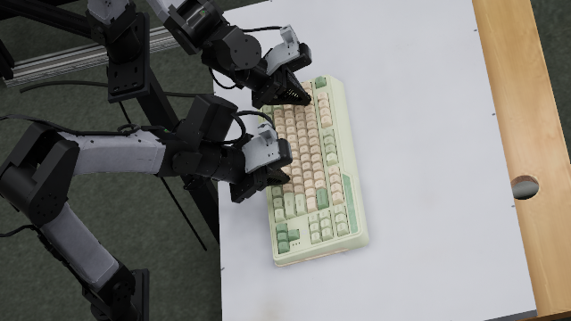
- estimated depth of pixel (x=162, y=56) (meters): 3.70
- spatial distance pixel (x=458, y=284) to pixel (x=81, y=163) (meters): 0.62
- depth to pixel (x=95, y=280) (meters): 2.16
